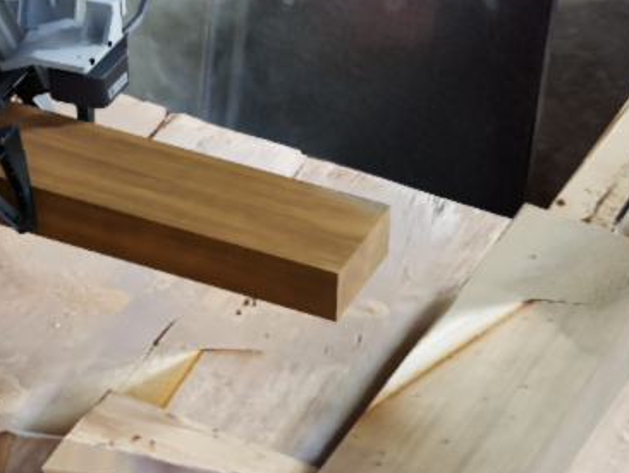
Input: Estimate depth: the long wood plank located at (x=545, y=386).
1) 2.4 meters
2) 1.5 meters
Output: 1
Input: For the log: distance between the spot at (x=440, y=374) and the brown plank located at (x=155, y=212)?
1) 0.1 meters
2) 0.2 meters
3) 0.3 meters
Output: 2
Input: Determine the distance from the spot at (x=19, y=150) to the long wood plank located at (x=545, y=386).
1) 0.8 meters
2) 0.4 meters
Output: 2
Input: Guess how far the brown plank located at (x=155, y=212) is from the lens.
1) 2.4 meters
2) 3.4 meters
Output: 1
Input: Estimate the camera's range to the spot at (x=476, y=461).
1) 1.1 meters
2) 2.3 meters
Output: 2
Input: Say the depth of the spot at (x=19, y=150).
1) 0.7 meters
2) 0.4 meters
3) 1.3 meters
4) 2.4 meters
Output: 4
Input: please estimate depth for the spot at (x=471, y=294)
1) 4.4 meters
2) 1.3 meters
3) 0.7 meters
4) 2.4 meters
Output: 4
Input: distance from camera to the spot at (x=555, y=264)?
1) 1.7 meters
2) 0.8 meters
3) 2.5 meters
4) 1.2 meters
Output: 3
